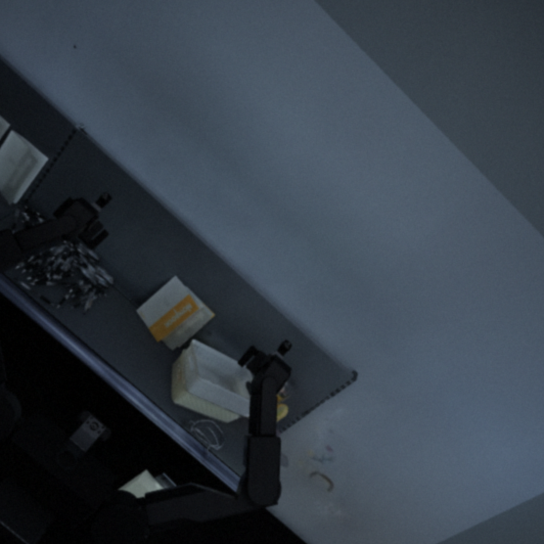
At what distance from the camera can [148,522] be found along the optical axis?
4.898 feet

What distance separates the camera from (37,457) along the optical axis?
1.39m

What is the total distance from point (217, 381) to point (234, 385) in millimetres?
67

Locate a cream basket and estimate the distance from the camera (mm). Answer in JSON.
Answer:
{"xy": [177, 394], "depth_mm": 1918}

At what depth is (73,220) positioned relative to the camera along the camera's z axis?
1.53 metres

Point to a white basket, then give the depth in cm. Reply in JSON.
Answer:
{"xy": [219, 378], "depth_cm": 207.3}

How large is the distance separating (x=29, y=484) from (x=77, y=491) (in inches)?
4.89

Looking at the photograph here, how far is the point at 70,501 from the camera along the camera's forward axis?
4.650ft

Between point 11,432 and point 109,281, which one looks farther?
point 109,281

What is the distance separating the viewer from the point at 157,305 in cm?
205.7

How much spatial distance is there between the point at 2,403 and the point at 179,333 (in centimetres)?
74.1

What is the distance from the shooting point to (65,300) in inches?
74.23

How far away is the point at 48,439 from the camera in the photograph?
56.60 inches

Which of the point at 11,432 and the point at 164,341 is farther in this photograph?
the point at 164,341

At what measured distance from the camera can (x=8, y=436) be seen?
1.42 metres

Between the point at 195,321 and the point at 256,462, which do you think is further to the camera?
the point at 195,321

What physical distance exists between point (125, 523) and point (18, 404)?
391 mm

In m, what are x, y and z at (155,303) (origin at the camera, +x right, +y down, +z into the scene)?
(-0.396, 0.108, 2.059)

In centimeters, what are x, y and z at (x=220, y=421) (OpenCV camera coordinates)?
(-17.1, 49.6, 201.9)
